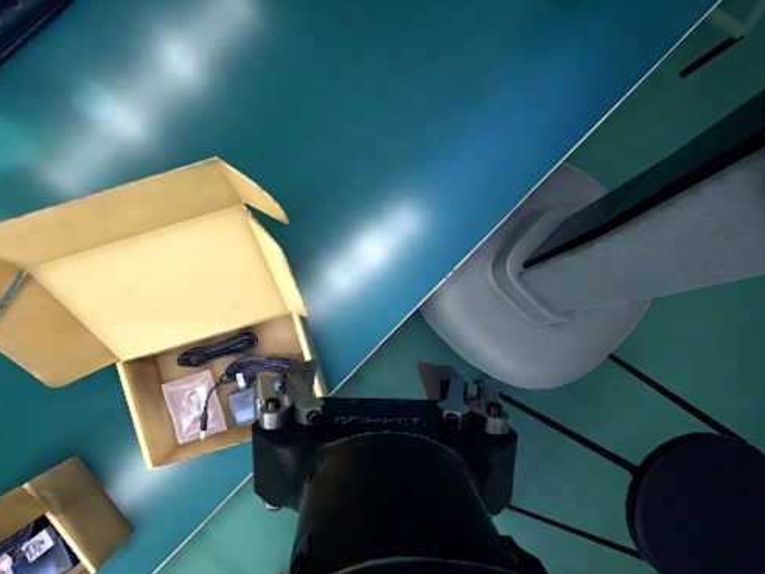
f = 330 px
Question: Compute the lateral displacement of the translucent plastic bag at (184,399) from the center of the fingertips.
Answer: Left 175 mm.

Question: Would the gripper still be short of the brown cardboard box at (109,304) after advancing 30 mm in the direction it points? (Y/N)
Answer: N.

Question: How long is a straight line from the fingertips to the power adapter at (244,392)?
Answer: 145 mm.

Question: how much to nudge the hand left or right for the brown cardboard box at (109,304)
Answer: Left 196 mm.

Question: how far do the fingers have to go forward to get to the black cable at (218,350)
Answer: 88 mm.

Question: How much should the end effector move right or left, up or down, and forward or back to get to the spot at (240,464)?
Answer: Left 127 mm, then down 142 mm, then forward 87 mm.

